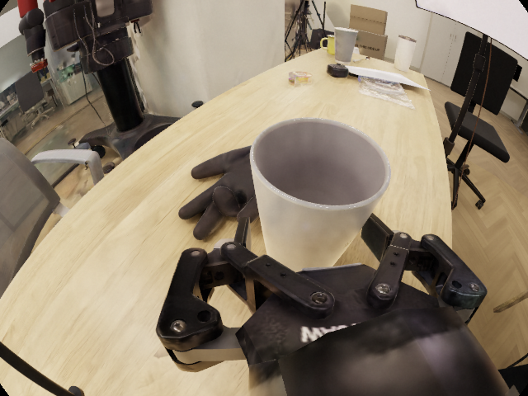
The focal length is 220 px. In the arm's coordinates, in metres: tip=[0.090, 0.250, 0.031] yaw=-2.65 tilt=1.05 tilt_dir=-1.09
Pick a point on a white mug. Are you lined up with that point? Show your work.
White mug: at (296, 191)
Spot straight below the gripper: (299, 251)
Error right in the picture ≈ -0.004 m
Error up in the picture ≈ 0.035 m
Picture right, in the arm's axes = (cos(yaw), sin(yaw)) = (cos(-2.65), sin(-2.65)) = (-0.882, -0.472)
Picture up, in the arm's axes = (-sin(yaw), cos(yaw)) = (0.472, -0.882)
Move = error right * picture right + error up * picture up = -0.004 * (-0.882, -0.472) + 0.035 * (0.472, -0.882) = (0.020, -0.029) m
Target = tip + move = (0.090, 0.250) + (0.020, -0.029) = (0.110, 0.221) m
Length of the move = sqrt(0.020^2 + (-0.029)^2) = 0.035 m
Lined up (within 0.02 m)? 0.035 >= 0.02, so no
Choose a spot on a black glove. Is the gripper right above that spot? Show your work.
Black glove: at (223, 200)
Spot straight below the gripper: (299, 251)
Error right in the picture ≈ -0.078 m
Error up in the picture ≈ 0.055 m
Picture right, in the arm's axes = (cos(yaw), sin(yaw)) = (cos(-2.65), sin(-2.65)) = (-0.882, -0.472)
Picture up, in the arm's axes = (-sin(yaw), cos(yaw)) = (0.472, -0.882)
Move = error right * picture right + error up * picture up = -0.078 * (-0.882, -0.472) + 0.055 * (0.472, -0.882) = (0.095, -0.012) m
Target = tip + move = (0.090, 0.250) + (0.095, -0.012) = (0.185, 0.238) m
Length of the move = sqrt(0.095^2 + (-0.012)^2) = 0.096 m
Lined up (within 0.02 m)? 0.096 >= 0.02, so no
